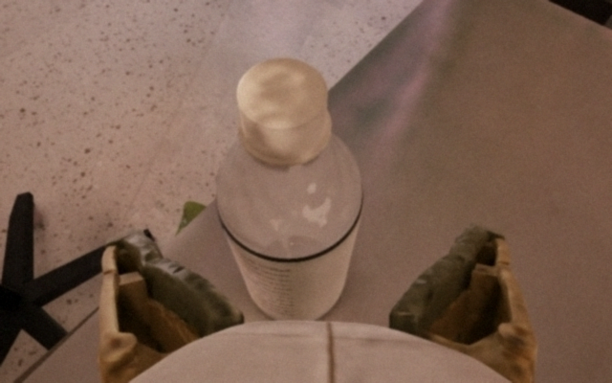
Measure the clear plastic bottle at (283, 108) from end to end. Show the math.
True span ≈ 3.5 cm
Endpoints: (282, 57), (286, 166)
Span in pixels = √((286 - 282)² + (166 - 57)²) = 109 px
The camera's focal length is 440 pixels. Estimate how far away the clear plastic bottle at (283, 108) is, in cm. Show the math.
Distance from the camera = focal length × true span / span in pixels = 440 × 3.5 / 109 = 14.1 cm
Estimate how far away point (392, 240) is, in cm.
32.6
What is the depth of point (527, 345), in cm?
9.5
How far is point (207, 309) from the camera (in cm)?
10.9
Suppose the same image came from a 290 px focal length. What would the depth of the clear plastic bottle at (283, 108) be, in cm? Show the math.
Distance from the camera = focal length × true span / span in pixels = 290 × 3.5 / 109 = 9.3 cm
